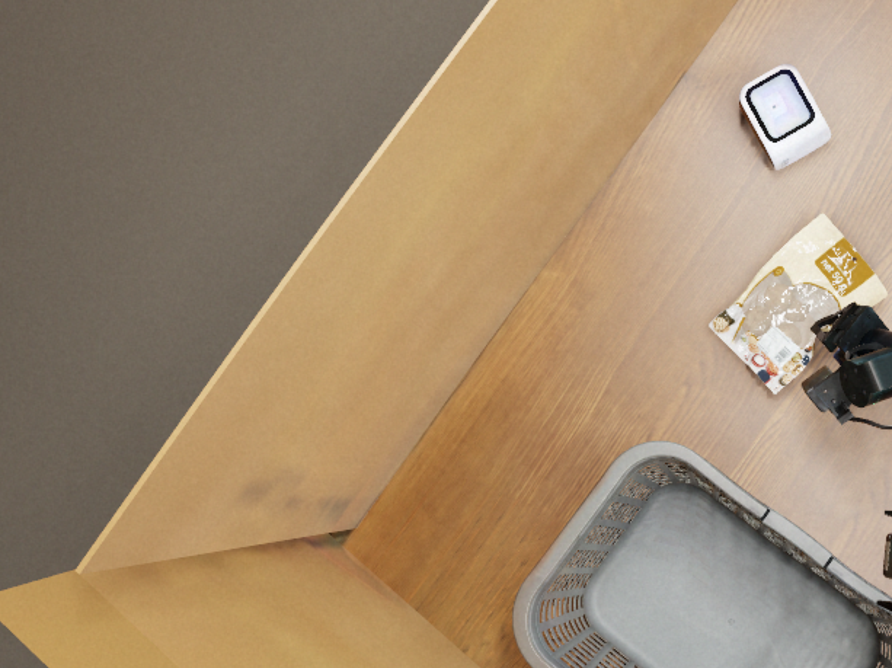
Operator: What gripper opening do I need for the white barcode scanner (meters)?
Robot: 0.09
